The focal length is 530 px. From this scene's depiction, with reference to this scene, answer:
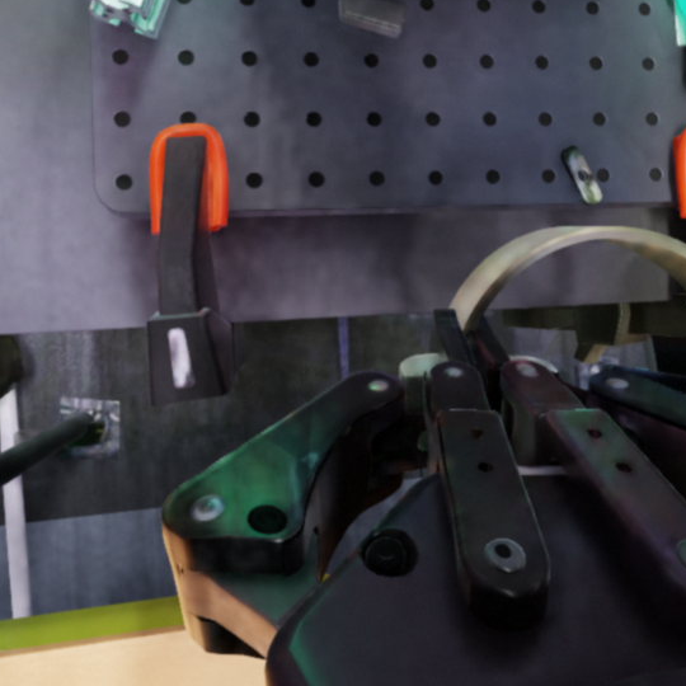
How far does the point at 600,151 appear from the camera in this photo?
0.749ft

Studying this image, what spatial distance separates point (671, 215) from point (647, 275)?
0.104 feet

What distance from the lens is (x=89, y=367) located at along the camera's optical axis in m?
1.031

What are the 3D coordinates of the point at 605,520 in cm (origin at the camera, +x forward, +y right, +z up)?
(8.4, 4.0, -2.7)

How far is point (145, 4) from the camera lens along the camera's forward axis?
18.1 cm

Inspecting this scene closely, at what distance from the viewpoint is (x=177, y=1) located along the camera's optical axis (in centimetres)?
20.3

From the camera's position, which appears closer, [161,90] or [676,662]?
[676,662]

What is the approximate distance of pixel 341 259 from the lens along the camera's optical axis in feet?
0.766

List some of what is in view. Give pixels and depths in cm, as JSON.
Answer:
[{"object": "slide nut", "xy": [587, 195], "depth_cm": 22.5}]

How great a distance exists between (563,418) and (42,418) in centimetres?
111.3

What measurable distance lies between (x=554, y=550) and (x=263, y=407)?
1013mm

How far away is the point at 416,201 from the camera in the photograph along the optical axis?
220 millimetres

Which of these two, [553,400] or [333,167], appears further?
[333,167]

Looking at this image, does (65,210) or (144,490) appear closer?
(65,210)

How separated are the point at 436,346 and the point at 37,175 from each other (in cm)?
18.0

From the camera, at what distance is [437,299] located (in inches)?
9.44

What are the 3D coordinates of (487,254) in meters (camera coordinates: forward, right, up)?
(0.241, 0.066, 0.041)

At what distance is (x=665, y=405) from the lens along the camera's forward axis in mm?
112
